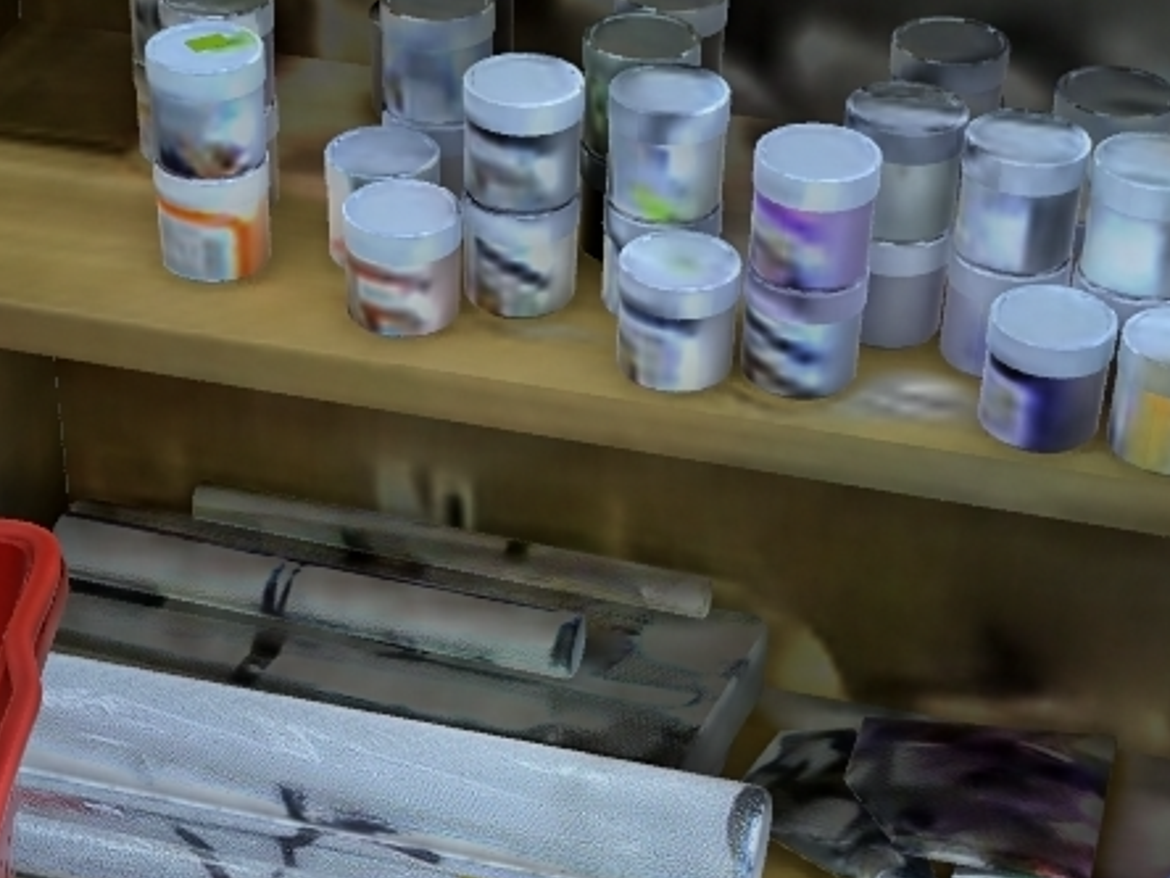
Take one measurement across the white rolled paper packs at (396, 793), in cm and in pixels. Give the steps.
True span ≈ 6.5 cm
Edges: (387, 840), (411, 720)
Span in the image = √((411 - 387)² + (840 - 720)²) = 122 px
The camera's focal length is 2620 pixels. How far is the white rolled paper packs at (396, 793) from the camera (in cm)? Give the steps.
Depth = focal length × true span / span in the image = 2620 × 6.5 / 122 = 139.6 cm
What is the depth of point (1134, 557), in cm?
144.8
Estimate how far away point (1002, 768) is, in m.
1.451
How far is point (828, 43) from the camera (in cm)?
132.2
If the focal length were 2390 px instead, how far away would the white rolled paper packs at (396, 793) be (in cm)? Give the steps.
Depth = focal length × true span / span in the image = 2390 × 6.5 / 122 = 127.3 cm
